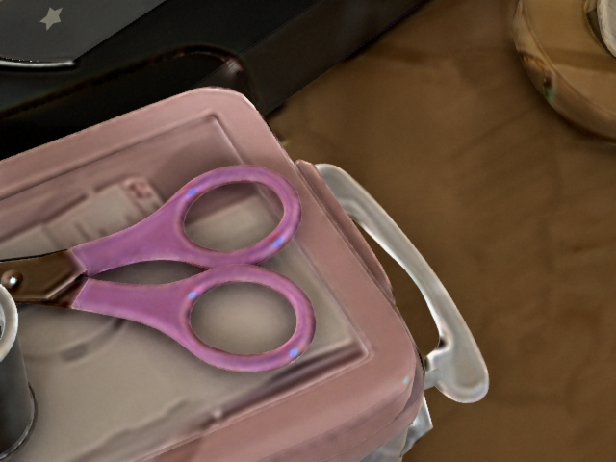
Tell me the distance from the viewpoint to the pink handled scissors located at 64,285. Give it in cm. Approximately 31.6 cm.
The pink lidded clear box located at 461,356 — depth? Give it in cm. Approximately 34.7 cm.
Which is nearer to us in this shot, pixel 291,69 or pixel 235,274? Pixel 235,274.
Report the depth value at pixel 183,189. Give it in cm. Approximately 33.0 cm.
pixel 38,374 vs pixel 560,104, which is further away Pixel 560,104.
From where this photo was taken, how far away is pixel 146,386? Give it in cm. Approximately 30.8 cm.
